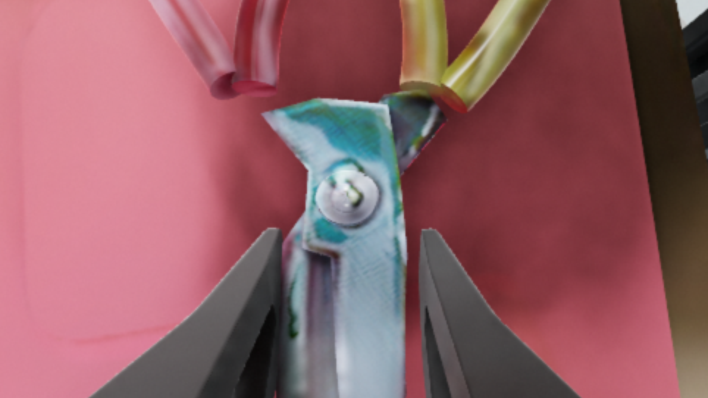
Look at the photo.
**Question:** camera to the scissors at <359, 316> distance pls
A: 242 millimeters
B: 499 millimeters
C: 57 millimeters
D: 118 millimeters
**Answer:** D: 118 millimeters

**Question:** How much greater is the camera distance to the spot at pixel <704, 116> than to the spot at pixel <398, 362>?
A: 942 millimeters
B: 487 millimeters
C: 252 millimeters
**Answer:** C: 252 millimeters

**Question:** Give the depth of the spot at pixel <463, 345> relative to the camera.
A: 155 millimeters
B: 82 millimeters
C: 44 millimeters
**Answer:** B: 82 millimeters

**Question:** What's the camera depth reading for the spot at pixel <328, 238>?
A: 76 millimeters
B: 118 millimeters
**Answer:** B: 118 millimeters

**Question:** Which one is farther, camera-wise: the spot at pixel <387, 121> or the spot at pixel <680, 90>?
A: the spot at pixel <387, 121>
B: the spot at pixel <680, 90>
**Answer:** B: the spot at pixel <680, 90>

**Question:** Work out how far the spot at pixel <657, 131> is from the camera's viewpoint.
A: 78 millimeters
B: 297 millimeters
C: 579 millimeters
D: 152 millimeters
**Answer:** D: 152 millimeters

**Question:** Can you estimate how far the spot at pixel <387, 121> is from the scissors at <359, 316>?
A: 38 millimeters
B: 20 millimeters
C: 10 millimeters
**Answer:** A: 38 millimeters

